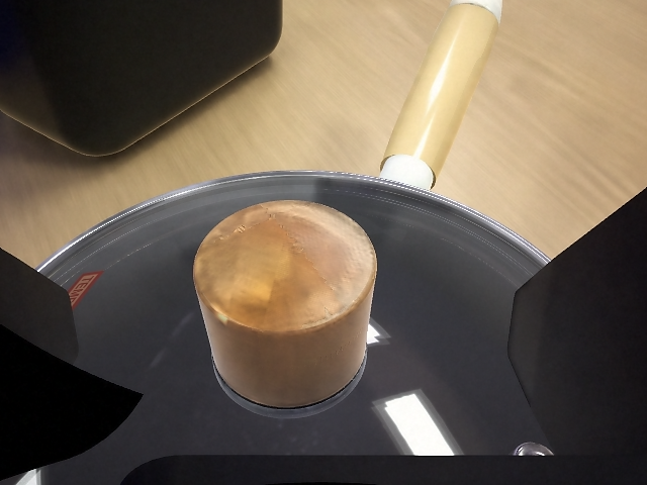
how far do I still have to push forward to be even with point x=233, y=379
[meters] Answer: 0.022 m
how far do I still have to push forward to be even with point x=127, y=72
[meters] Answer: 0.246 m
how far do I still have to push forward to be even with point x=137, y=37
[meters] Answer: 0.248 m
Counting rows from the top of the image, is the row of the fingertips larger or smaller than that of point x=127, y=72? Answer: Larger
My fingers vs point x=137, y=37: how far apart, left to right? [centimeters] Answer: 8.5 cm left
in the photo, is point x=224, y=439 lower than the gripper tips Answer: Yes
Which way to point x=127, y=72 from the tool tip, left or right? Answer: Left
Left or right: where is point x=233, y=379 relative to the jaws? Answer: Left
